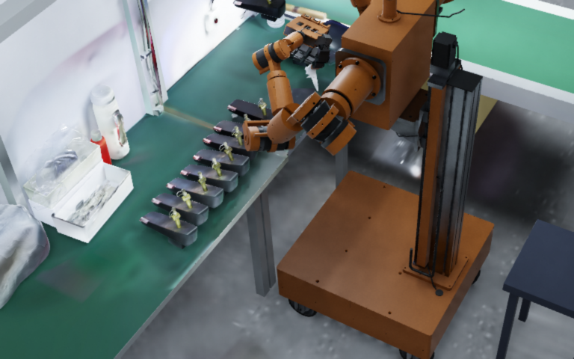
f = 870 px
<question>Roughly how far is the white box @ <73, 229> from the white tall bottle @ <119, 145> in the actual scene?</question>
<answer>roughly 0.37 m</answer>
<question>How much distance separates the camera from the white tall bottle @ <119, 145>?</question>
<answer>roughly 2.88 m</answer>
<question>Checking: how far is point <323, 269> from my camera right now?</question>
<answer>roughly 3.18 m</answer>
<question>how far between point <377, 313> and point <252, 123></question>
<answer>roughly 0.84 m</answer>
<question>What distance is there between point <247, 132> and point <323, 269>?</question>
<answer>roughly 0.76 m</answer>
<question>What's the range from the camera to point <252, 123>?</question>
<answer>roughly 2.66 m</answer>
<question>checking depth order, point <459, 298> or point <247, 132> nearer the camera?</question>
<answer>point <247, 132></answer>
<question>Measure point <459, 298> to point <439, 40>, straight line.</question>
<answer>roughly 1.09 m</answer>
